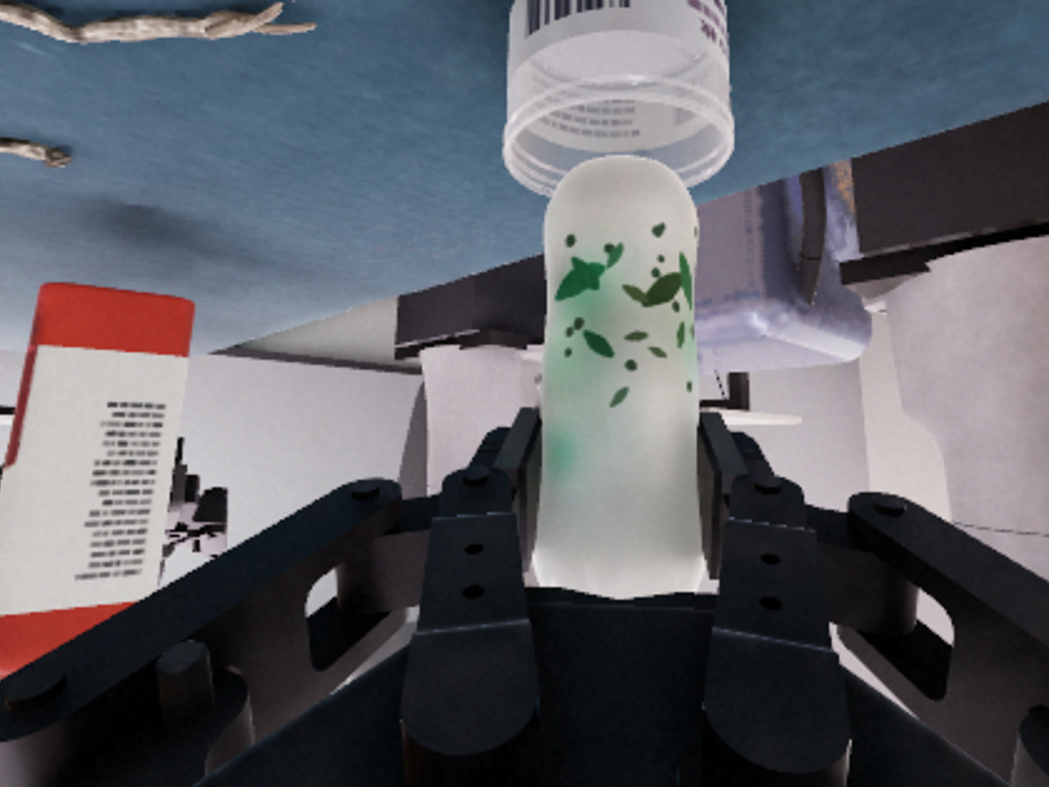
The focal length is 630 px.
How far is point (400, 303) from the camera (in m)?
0.70
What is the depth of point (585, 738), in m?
0.06
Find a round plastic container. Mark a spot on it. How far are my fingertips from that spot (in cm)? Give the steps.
Where the fingertips would meet: pixel (619, 458), depth ~ 15.1 cm
Round plastic container: pixel (595, 78), depth ~ 13.0 cm
Ahead = object depth - fingertip depth = 13.0 - 15.1 = -2.1 cm
Right of the fingertips ~ -0.6 cm
Down from the fingertips ~ -8.3 cm
Distance = sqrt(ahead**2 + right**2 + down**2) = sqrt((-2.1)**2 + (-0.6)**2 + (-8.3)**2) = 8.6 cm
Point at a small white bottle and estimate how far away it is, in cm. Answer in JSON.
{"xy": [630, 518], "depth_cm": 12.4}
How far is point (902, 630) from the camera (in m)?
0.10
